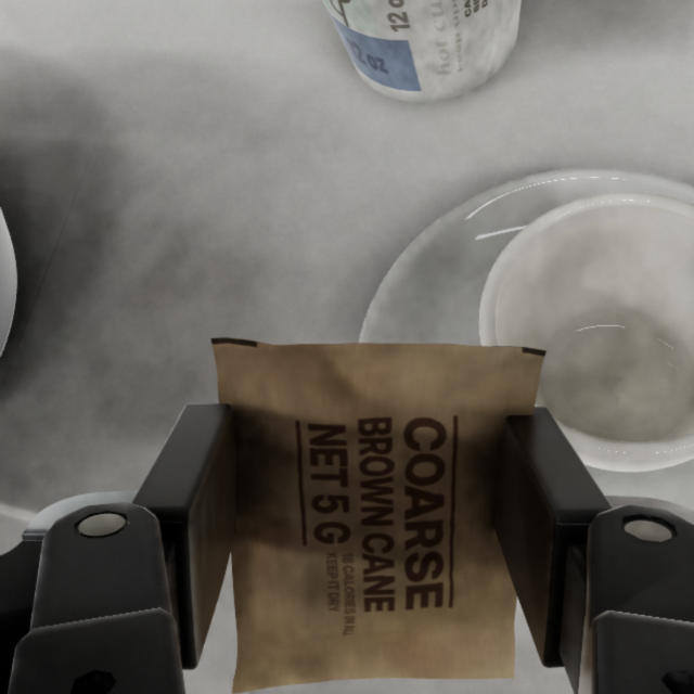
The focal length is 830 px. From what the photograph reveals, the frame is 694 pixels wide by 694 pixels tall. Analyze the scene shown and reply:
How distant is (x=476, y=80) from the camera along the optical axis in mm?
276

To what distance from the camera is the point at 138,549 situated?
0.080 metres

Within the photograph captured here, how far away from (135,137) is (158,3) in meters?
0.064

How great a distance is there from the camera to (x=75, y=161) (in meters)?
0.308

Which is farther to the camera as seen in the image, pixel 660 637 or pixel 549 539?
pixel 549 539

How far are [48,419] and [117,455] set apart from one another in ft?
0.097

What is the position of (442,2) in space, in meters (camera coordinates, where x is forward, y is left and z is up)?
(0.236, -0.027, 0.098)

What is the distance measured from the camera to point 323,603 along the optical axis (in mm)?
132

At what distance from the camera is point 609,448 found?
168 millimetres

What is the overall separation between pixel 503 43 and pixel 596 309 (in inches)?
4.05

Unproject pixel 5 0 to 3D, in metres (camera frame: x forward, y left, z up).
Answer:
(0.352, 0.145, 0.147)

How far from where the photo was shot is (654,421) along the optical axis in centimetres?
21.1

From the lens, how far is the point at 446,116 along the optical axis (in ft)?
0.914

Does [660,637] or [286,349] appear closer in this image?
[660,637]

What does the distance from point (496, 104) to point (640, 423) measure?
0.122 metres

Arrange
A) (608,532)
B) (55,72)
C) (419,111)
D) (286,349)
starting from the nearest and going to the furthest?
(608,532), (286,349), (419,111), (55,72)

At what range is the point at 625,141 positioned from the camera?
0.260 meters
